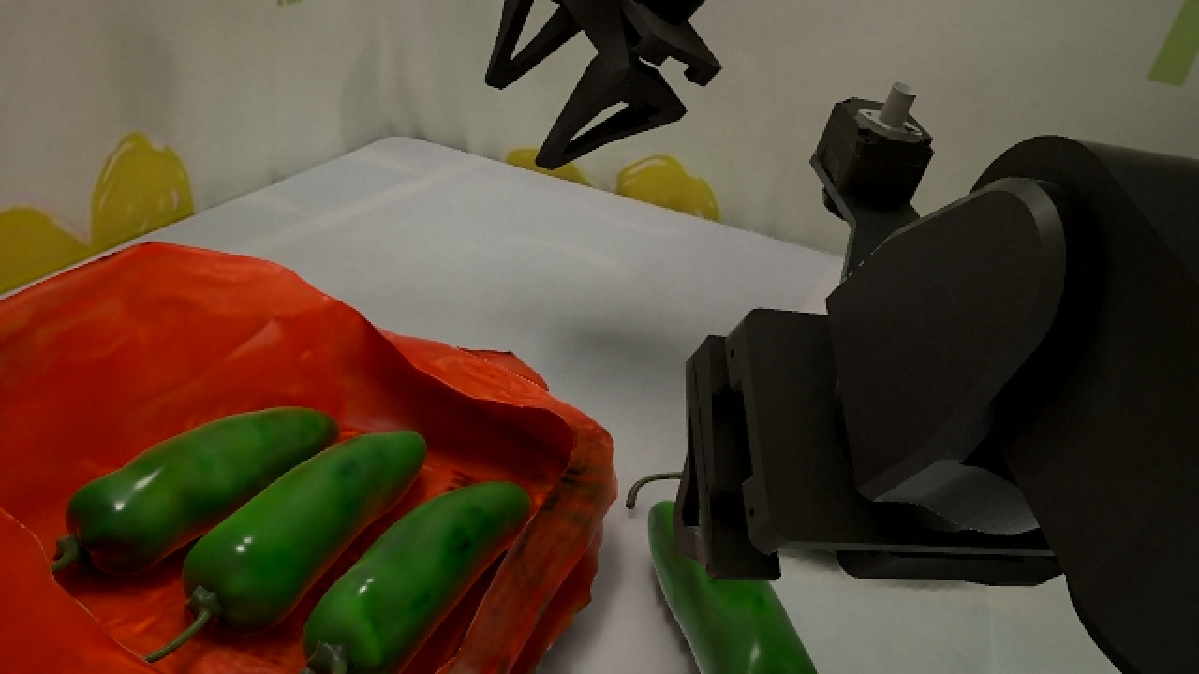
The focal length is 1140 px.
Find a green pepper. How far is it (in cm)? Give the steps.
Position in the image: (235, 596)
Opposite edges: (241, 507), (316, 582)
Size in the image = sqrt((316 - 241)^2 + (582 - 507)^2) = 106 px
Physical size ≈ 3.6 cm
Distance = focal length * physical size / size in the image = 1140 * 3.6 / 106 = 38.7 cm
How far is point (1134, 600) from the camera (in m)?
0.200
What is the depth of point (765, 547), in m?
0.290
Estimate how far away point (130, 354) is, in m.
0.452
